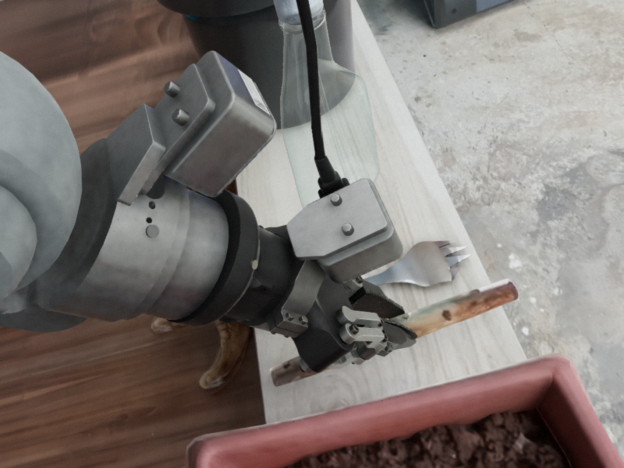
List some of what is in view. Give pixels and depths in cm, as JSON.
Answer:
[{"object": "wooden stick", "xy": [430, 317], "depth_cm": 37.4}, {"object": "terracotta planter", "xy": [399, 412], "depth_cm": 22.9}, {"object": "steel fork", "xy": [425, 272], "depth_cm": 44.4}]

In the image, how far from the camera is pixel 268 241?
25.8 cm

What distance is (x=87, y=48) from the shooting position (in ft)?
6.066

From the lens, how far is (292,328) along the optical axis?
10.41 inches

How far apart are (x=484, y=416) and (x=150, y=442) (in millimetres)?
845

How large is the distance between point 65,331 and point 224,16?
2.945 ft

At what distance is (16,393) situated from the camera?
1.056 meters

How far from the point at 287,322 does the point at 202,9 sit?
348 mm

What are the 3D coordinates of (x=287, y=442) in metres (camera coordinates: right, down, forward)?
(-0.011, 0.094, 0.231)

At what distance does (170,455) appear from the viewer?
0.915 metres

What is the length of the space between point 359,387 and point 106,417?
29.82 inches

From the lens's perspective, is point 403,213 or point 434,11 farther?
point 434,11

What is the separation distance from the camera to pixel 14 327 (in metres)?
0.224

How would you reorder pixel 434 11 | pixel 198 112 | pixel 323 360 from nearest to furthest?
pixel 198 112 → pixel 323 360 → pixel 434 11

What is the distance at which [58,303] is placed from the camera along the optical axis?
19.7 cm

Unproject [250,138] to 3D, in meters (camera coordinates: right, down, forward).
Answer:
(-0.023, -0.035, 0.188)

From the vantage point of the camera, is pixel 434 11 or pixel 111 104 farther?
pixel 111 104

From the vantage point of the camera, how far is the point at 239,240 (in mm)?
227
